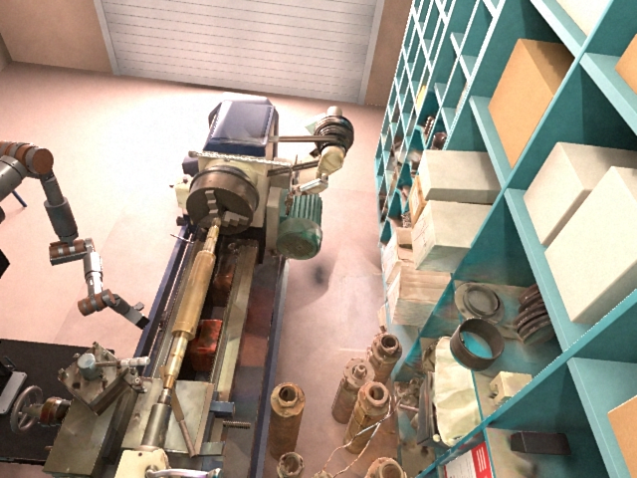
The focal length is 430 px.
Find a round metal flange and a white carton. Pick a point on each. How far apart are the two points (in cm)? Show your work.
Round metal flange: pixel (484, 307), depth ~ 130.7 cm
White carton: pixel (443, 246), depth ~ 126.4 cm
Offset in the image plane ~ 23.2 cm
Depth offset = 130.7 - 126.4 = 4.3 cm
Total distance = sqrt(offset in the image plane**2 + depth offset**2) = sqrt(23.2**2 + 4.3**2) = 23.6 cm
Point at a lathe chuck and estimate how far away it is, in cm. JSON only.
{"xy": [234, 185], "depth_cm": 153.0}
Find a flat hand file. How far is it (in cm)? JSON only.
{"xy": [178, 410], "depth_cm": 124.4}
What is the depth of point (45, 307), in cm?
246.0
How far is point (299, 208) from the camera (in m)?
2.081
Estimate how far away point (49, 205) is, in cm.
143.1
